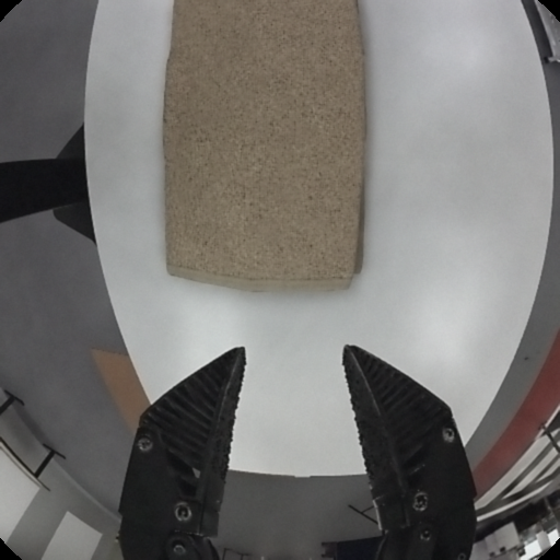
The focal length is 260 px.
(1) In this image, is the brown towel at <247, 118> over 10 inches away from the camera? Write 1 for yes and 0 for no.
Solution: 0
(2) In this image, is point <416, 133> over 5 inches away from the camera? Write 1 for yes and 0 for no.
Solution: 1
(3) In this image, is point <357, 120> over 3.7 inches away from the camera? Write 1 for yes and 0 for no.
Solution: 1
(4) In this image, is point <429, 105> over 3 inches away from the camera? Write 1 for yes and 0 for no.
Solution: 1
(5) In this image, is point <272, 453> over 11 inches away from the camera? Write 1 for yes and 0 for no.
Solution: 1
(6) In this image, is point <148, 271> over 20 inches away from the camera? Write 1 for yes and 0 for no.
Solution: 0
